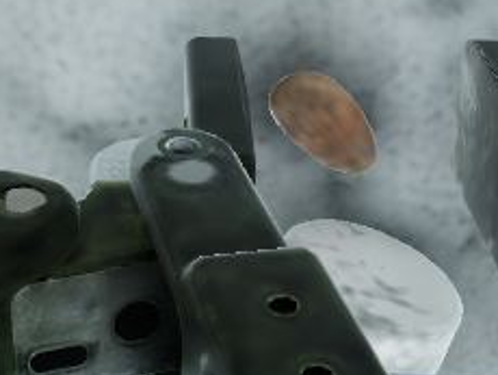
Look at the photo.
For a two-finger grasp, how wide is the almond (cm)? Something like 1.1 cm.
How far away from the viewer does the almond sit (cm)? The depth is 17.2 cm.
